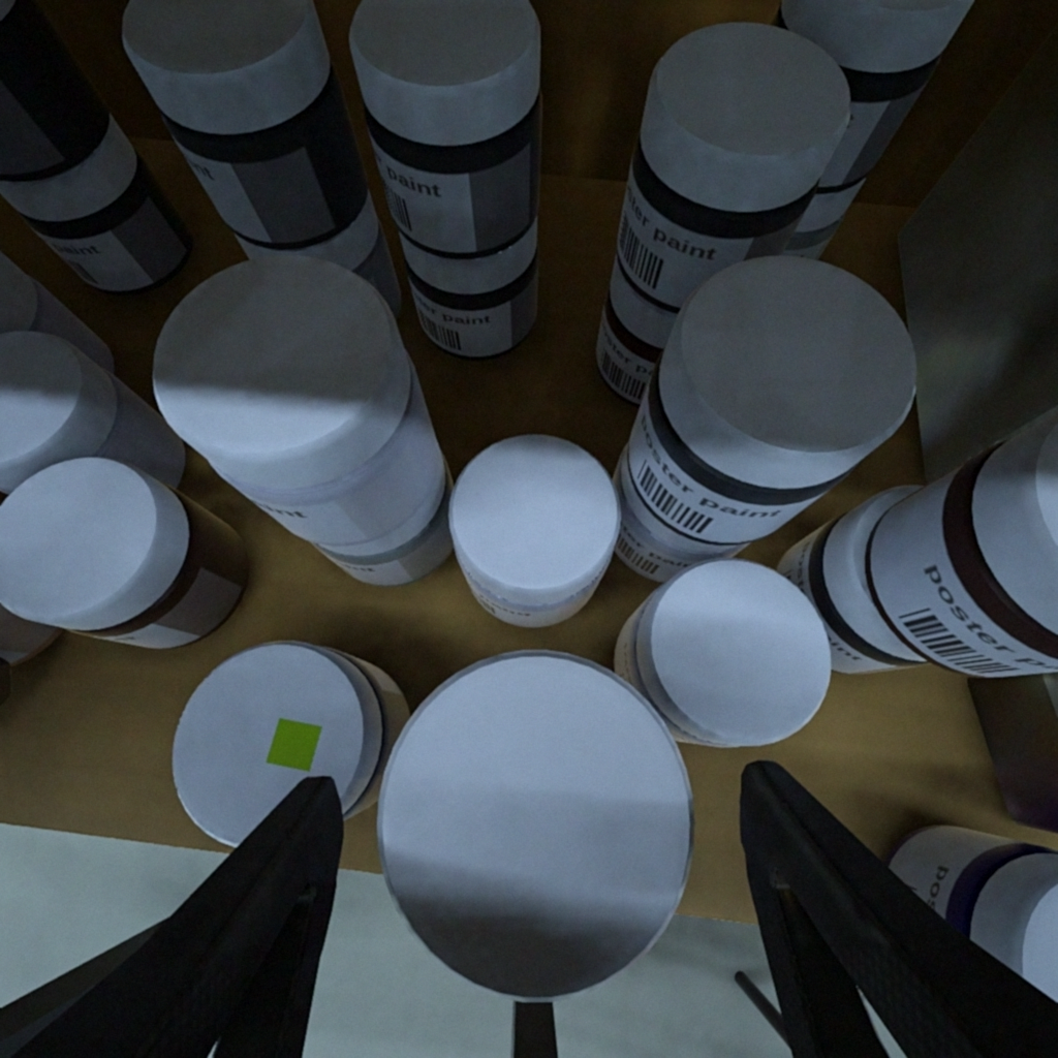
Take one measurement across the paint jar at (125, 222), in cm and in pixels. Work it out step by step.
Real size ~ 4.6 cm
Edge pixels: (66, 262), (167, 195)
Size in pixels = sqrt((167 - 66)**2 + (262 - 195)**2) = 121 px
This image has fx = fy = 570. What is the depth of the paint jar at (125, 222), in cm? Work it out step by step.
Depth = focal length * real size / size in pixels = 570 * 4.6 / 121 = 21.7 cm
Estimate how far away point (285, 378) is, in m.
0.105
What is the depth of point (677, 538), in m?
0.159
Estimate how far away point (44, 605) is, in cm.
14.3
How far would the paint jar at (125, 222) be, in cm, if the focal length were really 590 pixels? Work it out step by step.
Depth = focal length * real size / size in pixels = 590 * 4.6 / 121 = 22.4 cm
